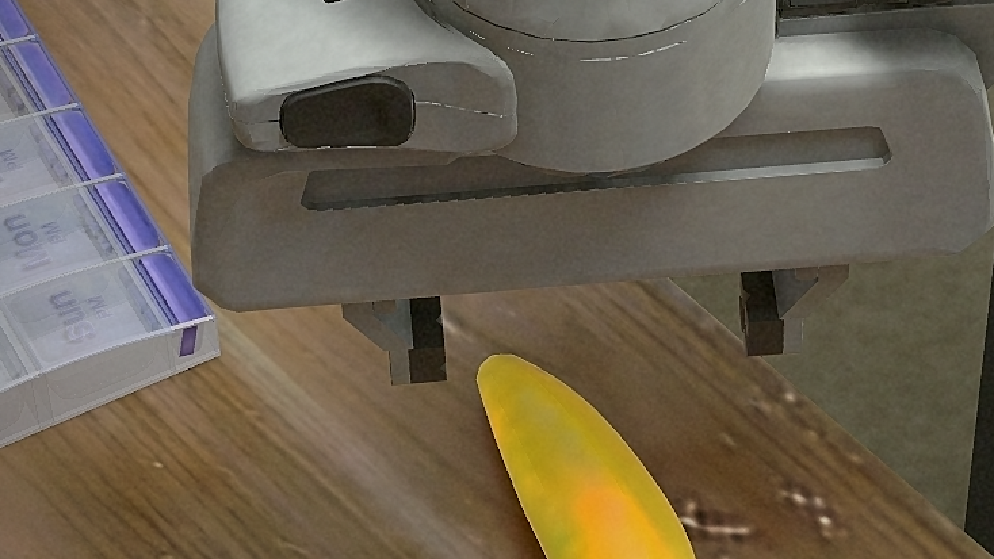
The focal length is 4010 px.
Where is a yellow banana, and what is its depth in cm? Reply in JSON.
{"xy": [523, 405], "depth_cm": 113.7}
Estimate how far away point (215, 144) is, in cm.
94.7
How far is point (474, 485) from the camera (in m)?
1.152
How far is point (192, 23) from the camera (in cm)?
126.9
